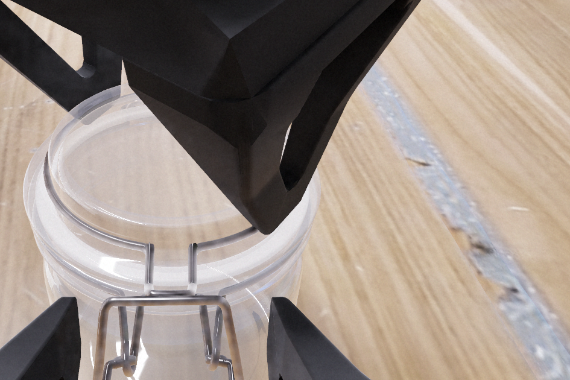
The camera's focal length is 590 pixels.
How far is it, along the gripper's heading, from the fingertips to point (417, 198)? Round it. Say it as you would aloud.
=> fifteen centimetres
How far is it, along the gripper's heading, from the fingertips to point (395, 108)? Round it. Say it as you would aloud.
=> twenty-two centimetres
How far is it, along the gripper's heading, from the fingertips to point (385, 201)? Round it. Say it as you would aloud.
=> fifteen centimetres
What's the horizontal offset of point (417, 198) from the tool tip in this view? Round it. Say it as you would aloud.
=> eleven centimetres right
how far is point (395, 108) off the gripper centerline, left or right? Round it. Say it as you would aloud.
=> twelve centimetres right
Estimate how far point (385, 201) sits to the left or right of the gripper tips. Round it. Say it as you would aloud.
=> nine centimetres right
